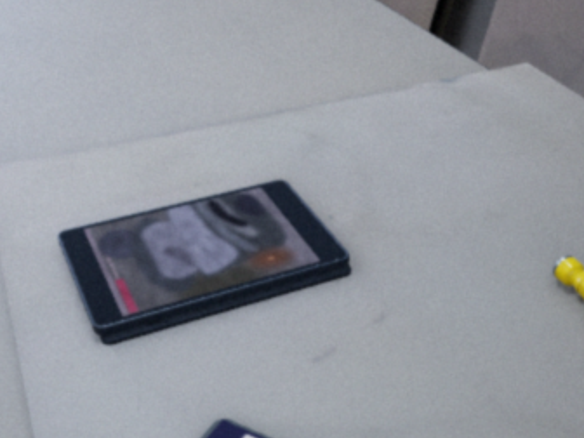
(1) How far from the camera would you say the spot at (157, 6) is? Reply in plain English.
Solution: By my estimate, the spot at (157, 6) is 1462 mm from the camera.
(2) Is the spot at (464, 148) farther from the camera than the black tablet at (205, 240), or is it the other way around? Reply in plain English.
Solution: Measured from the camera, the farther of the spot at (464, 148) and the black tablet at (205, 240) is the spot at (464, 148).
(3) What is the depth value of the spot at (576, 353)? Reply in plain English.
Solution: The distance from the camera to the spot at (576, 353) is 723 mm.
(4) Which of the two, the spot at (188, 216) or the spot at (510, 339), is further from the camera? Reply in plain English.
Solution: Comparing the spot at (510, 339) and the spot at (188, 216), the more distant object is the spot at (188, 216).
